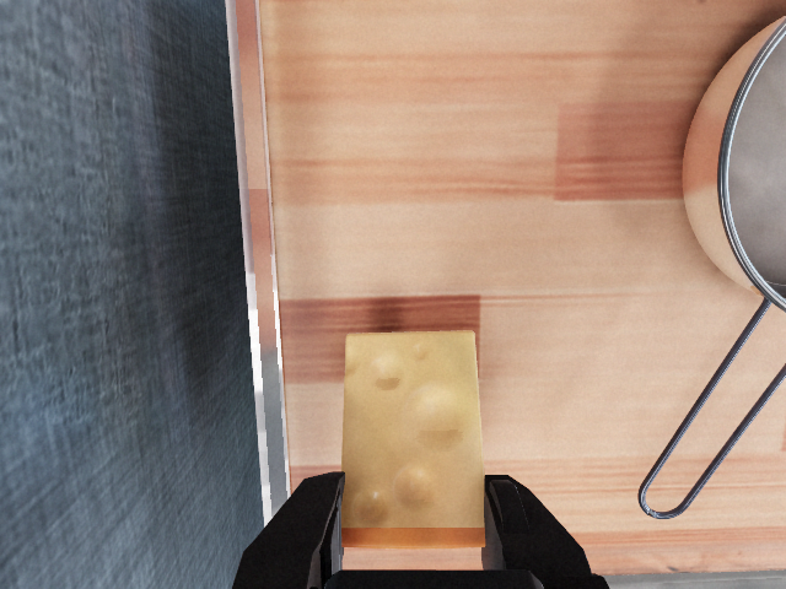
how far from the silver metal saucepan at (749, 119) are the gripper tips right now 158 millimetres, roughly.
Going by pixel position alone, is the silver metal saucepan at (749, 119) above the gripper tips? Yes.
